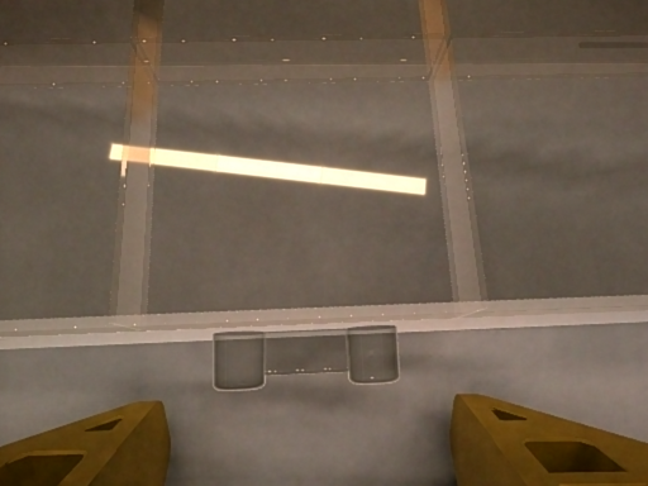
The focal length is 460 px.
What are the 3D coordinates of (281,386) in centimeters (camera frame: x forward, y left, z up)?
(10.1, 0.9, -3.2)

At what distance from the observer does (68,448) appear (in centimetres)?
7.1

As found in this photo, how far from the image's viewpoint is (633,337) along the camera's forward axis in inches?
4.18

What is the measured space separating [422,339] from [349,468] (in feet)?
0.10

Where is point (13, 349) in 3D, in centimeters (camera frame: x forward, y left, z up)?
(10.1, 6.9, -2.4)

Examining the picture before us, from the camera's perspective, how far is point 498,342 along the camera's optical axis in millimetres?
105

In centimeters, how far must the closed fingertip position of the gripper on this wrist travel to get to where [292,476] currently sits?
1.4

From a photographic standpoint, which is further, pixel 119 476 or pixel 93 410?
pixel 93 410

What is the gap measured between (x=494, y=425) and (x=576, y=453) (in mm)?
12

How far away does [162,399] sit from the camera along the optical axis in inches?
3.91

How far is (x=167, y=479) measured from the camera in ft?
0.31

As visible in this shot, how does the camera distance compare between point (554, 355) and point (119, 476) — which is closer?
point (119, 476)

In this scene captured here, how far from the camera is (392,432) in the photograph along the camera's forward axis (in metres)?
0.10

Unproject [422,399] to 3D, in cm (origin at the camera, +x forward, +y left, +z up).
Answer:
(10.1, -2.2, -3.4)

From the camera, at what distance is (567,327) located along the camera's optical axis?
0.349 ft

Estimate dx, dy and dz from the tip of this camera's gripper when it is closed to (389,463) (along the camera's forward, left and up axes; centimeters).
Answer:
(0.3, -1.7, -1.2)

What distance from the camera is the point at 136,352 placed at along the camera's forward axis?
10.2 centimetres

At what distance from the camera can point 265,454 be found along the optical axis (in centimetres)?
9.7

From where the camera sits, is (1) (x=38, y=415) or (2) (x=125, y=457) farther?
(1) (x=38, y=415)

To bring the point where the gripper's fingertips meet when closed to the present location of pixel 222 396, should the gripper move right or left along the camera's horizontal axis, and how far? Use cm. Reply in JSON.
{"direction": "left", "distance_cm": 1.9}

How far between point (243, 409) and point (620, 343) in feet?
0.28

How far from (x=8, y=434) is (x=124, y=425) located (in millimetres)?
38

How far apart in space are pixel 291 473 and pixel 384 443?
0.02m
